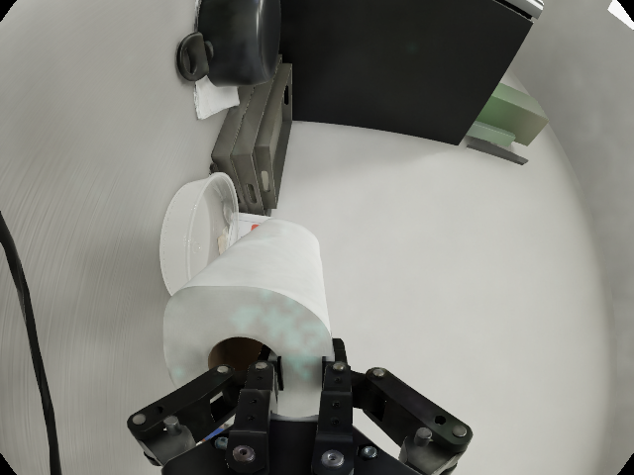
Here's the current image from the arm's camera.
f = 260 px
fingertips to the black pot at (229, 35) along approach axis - 0.22m
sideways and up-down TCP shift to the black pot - Left: 0.13m and up: 0.36m
